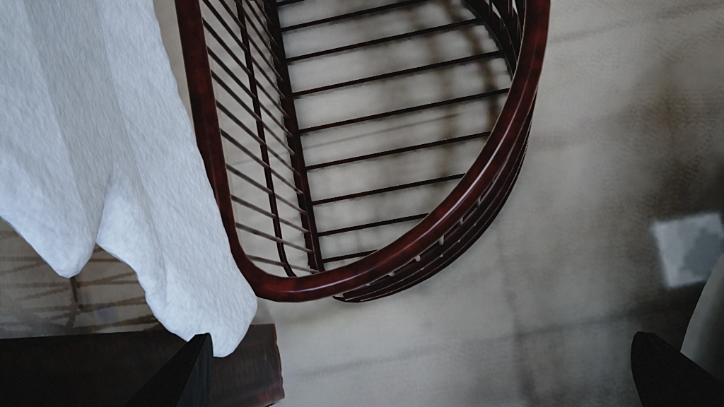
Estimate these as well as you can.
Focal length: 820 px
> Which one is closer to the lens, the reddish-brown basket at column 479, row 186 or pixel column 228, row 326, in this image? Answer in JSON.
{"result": "pixel column 228, row 326"}
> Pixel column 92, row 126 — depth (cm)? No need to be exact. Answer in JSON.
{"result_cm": 31}
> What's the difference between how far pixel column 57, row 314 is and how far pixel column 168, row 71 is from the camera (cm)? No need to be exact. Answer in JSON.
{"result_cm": 9}
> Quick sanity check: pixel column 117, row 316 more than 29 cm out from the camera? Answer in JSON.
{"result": true}
